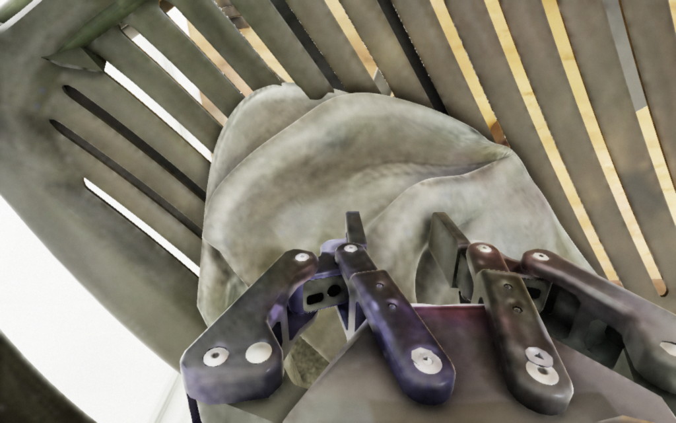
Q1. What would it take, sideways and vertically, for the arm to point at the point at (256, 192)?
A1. Left 80 mm / up 8 mm

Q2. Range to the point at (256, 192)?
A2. 200 mm

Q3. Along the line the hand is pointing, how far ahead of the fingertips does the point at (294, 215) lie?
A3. 48 mm

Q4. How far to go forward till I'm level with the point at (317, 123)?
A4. 33 mm

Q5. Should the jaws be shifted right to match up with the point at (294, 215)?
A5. No

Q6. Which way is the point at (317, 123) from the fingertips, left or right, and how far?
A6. Left 40 mm

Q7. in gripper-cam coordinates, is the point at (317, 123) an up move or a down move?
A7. Up

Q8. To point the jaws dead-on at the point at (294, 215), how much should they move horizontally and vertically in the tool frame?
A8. Left 58 mm / down 13 mm

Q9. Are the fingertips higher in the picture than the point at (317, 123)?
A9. No

